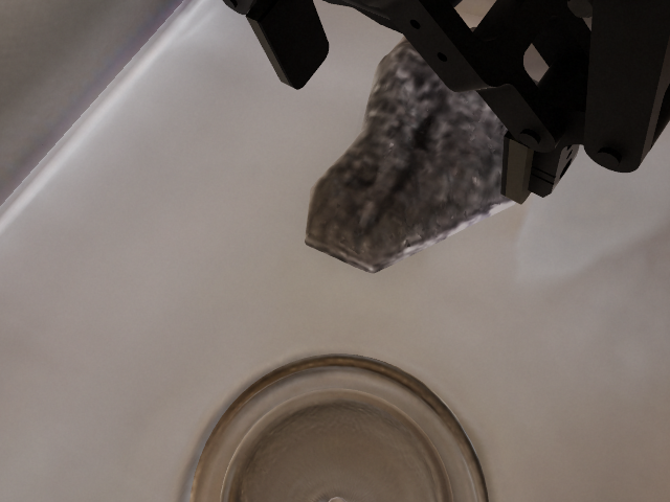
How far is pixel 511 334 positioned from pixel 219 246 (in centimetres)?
13.1

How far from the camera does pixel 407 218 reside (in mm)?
229

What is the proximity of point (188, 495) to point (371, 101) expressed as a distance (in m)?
0.18

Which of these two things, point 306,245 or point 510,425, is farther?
point 306,245

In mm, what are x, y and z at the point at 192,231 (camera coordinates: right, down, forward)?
(-65, -9, 255)

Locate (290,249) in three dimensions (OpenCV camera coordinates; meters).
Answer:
(-0.020, -0.001, 0.248)

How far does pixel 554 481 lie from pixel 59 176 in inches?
9.87

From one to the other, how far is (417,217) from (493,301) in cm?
4.6

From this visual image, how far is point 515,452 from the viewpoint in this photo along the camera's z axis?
20.1 centimetres

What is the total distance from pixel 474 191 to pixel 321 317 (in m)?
0.08

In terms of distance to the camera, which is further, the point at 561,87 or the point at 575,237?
the point at 575,237

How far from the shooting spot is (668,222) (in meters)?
0.22

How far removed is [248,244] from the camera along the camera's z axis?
0.25 meters

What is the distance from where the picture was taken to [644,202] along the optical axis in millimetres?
230

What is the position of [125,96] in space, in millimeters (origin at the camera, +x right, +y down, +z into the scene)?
(-109, -80, 288)

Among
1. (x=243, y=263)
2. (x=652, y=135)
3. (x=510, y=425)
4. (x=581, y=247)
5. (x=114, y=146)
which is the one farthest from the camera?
(x=114, y=146)

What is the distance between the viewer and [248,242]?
25.1cm

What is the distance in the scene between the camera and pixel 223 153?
0.27m

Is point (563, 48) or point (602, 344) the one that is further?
point (602, 344)

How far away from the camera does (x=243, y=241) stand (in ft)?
0.83

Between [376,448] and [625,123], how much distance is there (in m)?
0.17

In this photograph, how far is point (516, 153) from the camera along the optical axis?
0.14 metres

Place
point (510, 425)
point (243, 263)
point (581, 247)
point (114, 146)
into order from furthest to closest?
point (114, 146), point (243, 263), point (581, 247), point (510, 425)
